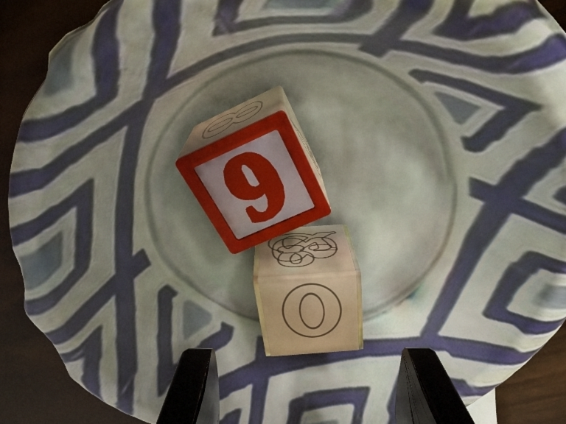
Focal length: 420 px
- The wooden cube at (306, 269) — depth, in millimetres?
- Maybe 120 millimetres.
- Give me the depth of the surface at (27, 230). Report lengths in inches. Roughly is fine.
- Somewhere near 4 inches.
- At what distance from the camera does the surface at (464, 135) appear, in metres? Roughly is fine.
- Estimated at 0.12 metres.
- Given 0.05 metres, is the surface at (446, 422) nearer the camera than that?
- No.
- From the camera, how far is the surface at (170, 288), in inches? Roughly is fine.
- About 6 inches.
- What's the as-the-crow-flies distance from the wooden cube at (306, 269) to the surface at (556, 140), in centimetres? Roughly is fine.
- Estimated: 7 centimetres.
